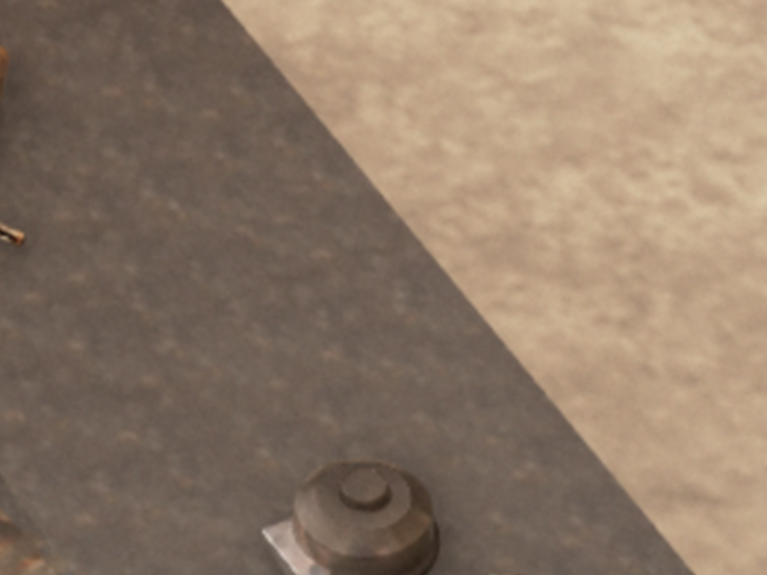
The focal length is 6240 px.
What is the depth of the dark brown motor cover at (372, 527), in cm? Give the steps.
Real size ≈ 8.9 cm
Edge pixels: (263, 527), (439, 527)
Size in the image = 439 − 263 = 176 px
Depth = focal length × real size ÷ size in the image = 6240 × 8.9 ÷ 176 = 315.5 cm
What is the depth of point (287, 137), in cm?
338.2
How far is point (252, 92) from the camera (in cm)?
340.8
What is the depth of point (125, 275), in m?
3.297
